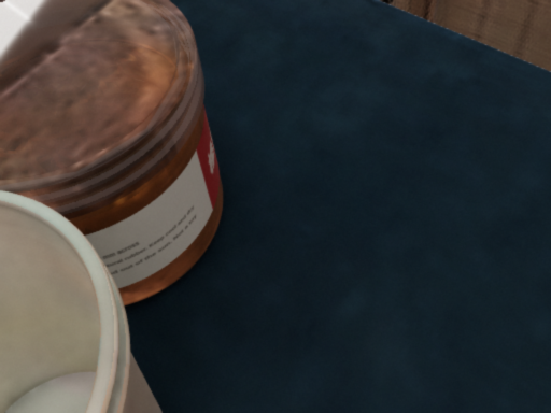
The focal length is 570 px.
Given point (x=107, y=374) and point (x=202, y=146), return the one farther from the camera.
point (x=202, y=146)

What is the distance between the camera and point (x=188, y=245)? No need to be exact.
0.18 m

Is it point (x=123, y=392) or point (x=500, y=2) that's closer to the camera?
point (x=123, y=392)

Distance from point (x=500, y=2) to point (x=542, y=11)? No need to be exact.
0.06 m

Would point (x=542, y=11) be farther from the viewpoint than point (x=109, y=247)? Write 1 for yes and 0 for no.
1

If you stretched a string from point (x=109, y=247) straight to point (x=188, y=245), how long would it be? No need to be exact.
0.03 m

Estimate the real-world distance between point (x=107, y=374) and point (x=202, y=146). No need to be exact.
0.10 m

